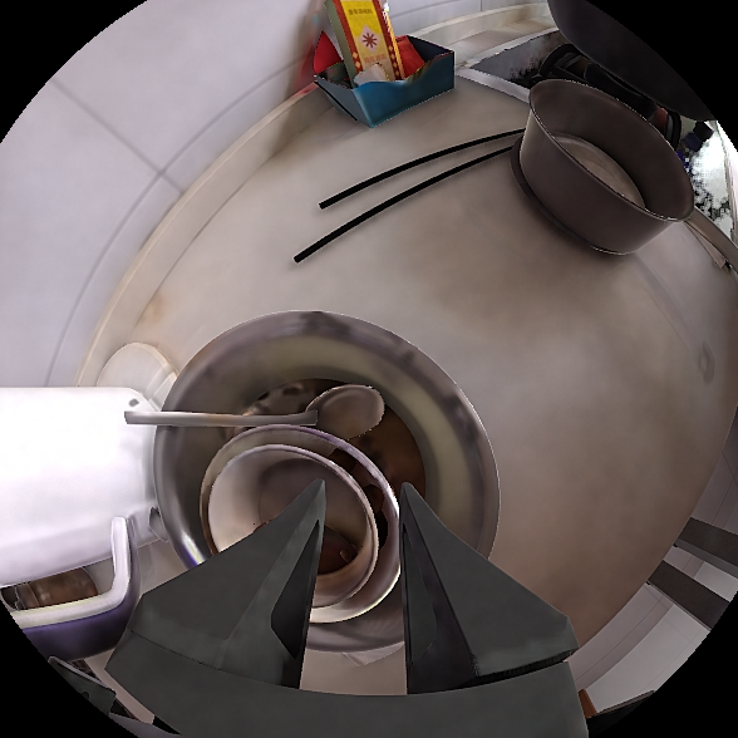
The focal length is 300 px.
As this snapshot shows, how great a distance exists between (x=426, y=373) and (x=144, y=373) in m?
0.258

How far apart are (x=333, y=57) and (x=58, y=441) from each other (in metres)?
0.417

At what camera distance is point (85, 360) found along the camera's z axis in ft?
0.739

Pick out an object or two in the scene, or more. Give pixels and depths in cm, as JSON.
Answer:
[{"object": "dark grey saucepan", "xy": [580, 186], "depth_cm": 14.1}, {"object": "yellow red box", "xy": [360, 39], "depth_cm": 16.5}, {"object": "cup", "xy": [234, 516], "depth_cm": 17.2}, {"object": "black chopstick", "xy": [387, 175], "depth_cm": 22.4}, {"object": "steel spoon", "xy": [363, 413], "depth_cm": 20.1}, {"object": "blue holder", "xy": [369, 99], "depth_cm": 20.4}]

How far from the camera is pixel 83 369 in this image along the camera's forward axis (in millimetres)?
225

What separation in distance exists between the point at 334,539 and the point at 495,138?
0.375m

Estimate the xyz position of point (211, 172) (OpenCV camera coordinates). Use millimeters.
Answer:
(-156, -196, 222)

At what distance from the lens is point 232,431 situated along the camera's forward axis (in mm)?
217

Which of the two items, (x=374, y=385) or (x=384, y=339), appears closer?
(x=384, y=339)

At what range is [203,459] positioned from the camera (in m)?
0.198

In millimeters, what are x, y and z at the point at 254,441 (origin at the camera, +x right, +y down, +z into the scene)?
(-73, 46, 175)

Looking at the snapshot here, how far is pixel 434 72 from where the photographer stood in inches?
7.93

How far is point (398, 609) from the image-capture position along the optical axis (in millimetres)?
139

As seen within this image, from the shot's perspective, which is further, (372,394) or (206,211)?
(206,211)

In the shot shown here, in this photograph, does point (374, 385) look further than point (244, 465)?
Yes

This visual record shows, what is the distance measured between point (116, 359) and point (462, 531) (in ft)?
1.166

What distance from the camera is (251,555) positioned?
0.049 metres

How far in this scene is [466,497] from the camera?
14.0 cm
